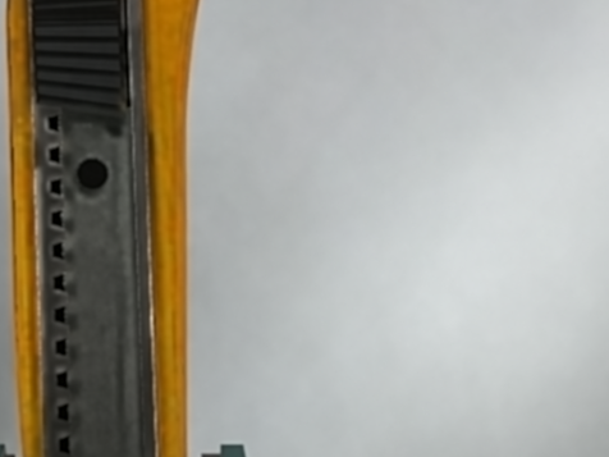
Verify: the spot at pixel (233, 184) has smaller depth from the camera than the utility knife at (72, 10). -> No
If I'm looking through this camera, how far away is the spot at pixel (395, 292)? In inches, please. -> The depth is 16.0 inches.
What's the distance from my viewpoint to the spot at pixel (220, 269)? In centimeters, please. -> I'd say 38.9 centimeters.
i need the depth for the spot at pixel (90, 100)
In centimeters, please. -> The spot at pixel (90, 100) sits about 13.4 centimeters away.
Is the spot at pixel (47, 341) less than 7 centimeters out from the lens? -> No
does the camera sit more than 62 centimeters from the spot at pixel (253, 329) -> No
